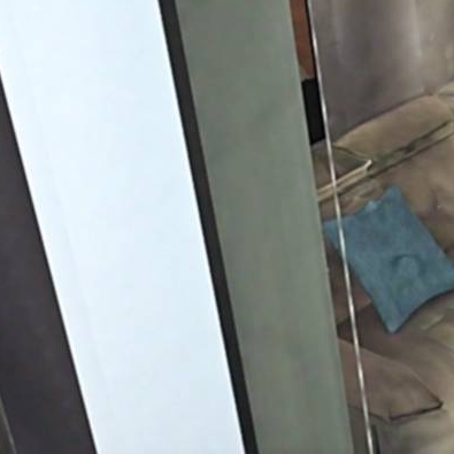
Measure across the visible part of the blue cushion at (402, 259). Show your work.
Physical size ≈ 37.9 cm
Edge pixels: (367, 202), (427, 298)
Apparent size = √((427 - 367)² + (298 - 202)²) = 113 px
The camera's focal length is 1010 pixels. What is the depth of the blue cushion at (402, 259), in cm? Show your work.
Distance = focal length × physical size / apparent size = 1010 × 37.9 / 113 = 338.8 cm
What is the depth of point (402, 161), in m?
3.70
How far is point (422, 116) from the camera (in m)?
3.81
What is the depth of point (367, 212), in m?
3.36
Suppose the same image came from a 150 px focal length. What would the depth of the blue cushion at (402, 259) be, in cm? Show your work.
Distance = focal length × physical size / apparent size = 150 × 37.9 / 113 = 50.3 cm
